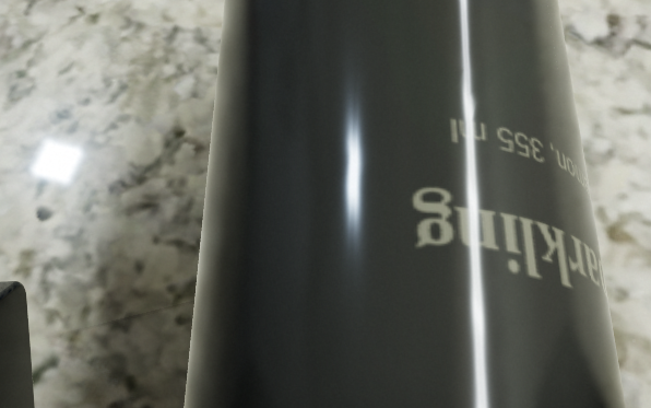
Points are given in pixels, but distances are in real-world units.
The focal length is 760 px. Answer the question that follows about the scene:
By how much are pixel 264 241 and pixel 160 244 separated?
0.071 meters

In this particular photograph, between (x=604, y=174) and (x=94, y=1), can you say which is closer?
(x=604, y=174)

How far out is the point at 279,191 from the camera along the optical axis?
0.344 feet

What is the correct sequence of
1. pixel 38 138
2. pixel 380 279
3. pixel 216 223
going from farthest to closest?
pixel 38 138, pixel 216 223, pixel 380 279

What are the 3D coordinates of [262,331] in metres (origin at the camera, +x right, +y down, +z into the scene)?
(-0.008, 0.016, 0.097)

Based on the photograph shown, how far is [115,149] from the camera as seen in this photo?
0.179m

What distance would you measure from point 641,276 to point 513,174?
2.98 inches

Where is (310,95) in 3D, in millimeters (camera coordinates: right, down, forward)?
(-2, -16, 109)

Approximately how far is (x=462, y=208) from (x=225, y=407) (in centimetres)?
3.9

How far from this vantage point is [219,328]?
0.340 feet

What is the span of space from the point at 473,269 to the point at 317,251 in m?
0.020

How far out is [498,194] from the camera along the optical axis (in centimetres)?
10.1

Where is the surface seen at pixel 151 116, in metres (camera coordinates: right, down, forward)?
(-0.042, -0.021, 0.183)

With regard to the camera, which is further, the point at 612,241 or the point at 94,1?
the point at 94,1

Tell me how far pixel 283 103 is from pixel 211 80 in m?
0.081

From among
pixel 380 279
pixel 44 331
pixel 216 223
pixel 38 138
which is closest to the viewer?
pixel 380 279

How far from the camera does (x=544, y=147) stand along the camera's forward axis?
10.9 centimetres

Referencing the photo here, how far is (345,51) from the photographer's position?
0.362 feet

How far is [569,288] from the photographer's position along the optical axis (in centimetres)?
10.1

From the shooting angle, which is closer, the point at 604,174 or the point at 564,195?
the point at 564,195

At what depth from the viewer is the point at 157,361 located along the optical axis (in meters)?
0.156

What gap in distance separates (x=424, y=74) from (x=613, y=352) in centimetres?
4.6

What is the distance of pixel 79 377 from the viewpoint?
6.10 inches
